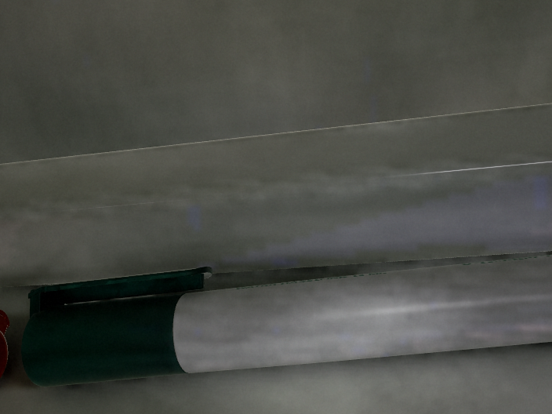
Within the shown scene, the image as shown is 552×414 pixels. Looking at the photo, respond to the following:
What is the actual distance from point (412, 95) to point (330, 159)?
335mm

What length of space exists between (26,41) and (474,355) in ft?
1.46

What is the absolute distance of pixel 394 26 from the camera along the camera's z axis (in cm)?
41.6

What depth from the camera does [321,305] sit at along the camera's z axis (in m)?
0.12

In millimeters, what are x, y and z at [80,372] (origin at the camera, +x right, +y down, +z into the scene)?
(-42, 35, 132)

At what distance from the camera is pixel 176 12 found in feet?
1.42

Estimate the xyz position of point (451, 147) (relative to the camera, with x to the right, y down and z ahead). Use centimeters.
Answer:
(4.0, -1.4, 13.2)

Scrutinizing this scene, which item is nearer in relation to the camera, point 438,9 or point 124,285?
point 124,285

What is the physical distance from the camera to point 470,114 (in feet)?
0.46

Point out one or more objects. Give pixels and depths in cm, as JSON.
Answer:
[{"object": "marker", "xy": [427, 301], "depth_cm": 11.6}]

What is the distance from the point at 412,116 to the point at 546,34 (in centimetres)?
11.5

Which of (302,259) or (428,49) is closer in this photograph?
(302,259)

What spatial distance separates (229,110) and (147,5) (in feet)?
0.34

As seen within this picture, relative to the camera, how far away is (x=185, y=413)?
129 mm

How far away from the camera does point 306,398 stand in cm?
12.5

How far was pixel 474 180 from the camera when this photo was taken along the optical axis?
12.7 cm

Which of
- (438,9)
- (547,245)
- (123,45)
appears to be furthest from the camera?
(123,45)

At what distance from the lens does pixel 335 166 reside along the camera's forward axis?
13.6 centimetres
